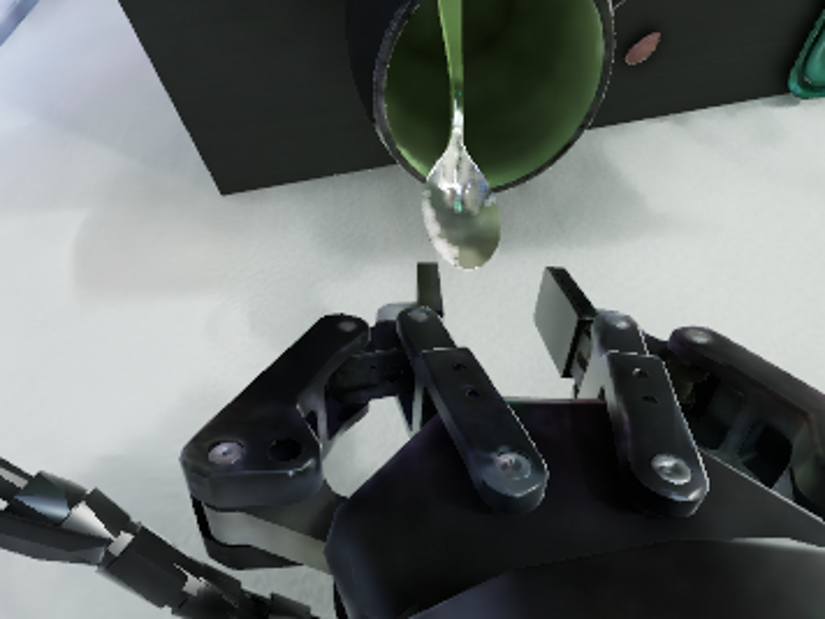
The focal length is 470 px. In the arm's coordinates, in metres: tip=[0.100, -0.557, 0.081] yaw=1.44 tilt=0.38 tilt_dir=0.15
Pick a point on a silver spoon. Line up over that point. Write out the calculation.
Silver spoon: at (457, 200)
Spot straight below the gripper: (456, 181)
Offset right in the image ≈ 0.001 m
Offset up in the image ≈ -0.005 m
Image right, in the arm's axes = (cos(yaw), sin(yaw)) = (cos(1.44), sin(1.44)) = (0.130, 0.991)
Image up, in the arm's axes = (-sin(yaw), cos(yaw)) = (-0.991, 0.130)
Move = offset right × image right + offset up × image up = 0.001 × (0.130, 0.991) + (-0.005) × (-0.991, 0.130) = (0.005, 0.000) m
Goal = tip + move = (0.100, -0.557) + (0.005, 0.000) = (0.105, -0.557) m
Length of the move = √(0.005² + 0.000²) = 0.005 m
Already lined up (within 0.02 m)? 0.005 < 0.02, so yes
